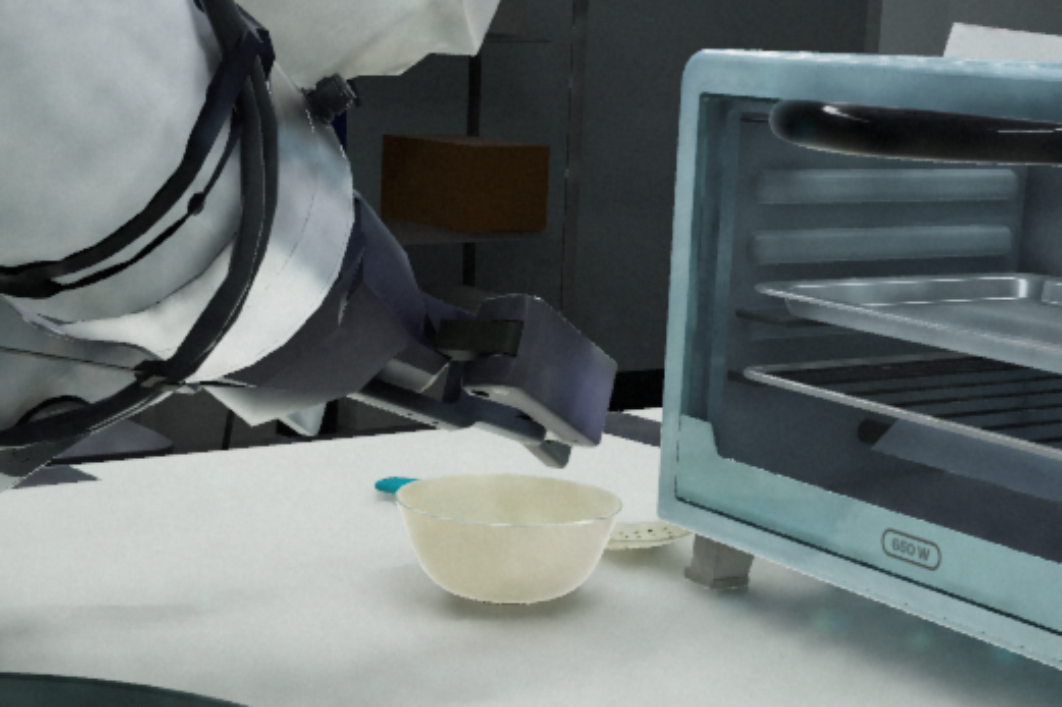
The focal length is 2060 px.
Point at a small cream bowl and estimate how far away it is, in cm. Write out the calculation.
Location: (541, 530)
Edge pixels: (409, 538), (608, 538)
Span in the image = 608 − 409 = 199 px
Actual span ≈ 7.1 cm
Depth = focal length × actual span / span in the image = 2060 × 7.1 / 199 = 73.5 cm
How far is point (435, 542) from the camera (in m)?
0.722
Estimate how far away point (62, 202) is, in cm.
42.9
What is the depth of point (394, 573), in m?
0.780
